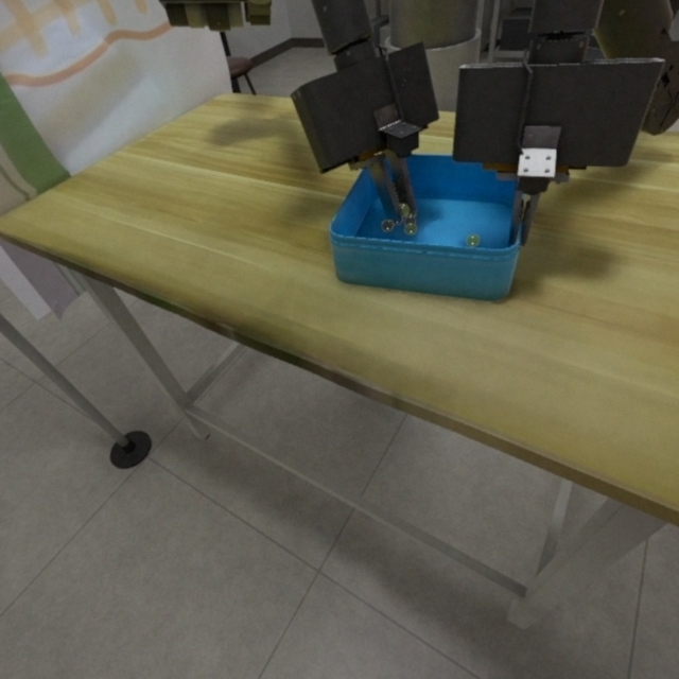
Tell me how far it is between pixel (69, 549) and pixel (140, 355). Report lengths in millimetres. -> The actual distance between pixel (69, 549) and pixel (140, 355) is close to 563 mm.
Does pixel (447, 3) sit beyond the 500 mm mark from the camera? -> yes
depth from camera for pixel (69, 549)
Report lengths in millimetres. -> Seen from the camera, pixel (69, 549) lies at a depth of 1051 mm.
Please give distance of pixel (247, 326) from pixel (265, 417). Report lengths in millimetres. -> The real-world distance between pixel (247, 326) and pixel (265, 417) is approximately 848 mm.
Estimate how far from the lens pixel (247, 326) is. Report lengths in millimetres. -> Pixel (247, 326) has a depth from the camera of 443 mm.
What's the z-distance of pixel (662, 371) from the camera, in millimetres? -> The distance between the lens and pixel (662, 371) is 346 mm.
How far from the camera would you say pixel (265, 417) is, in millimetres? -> The z-distance from the camera to pixel (265, 417) is 1245 mm.
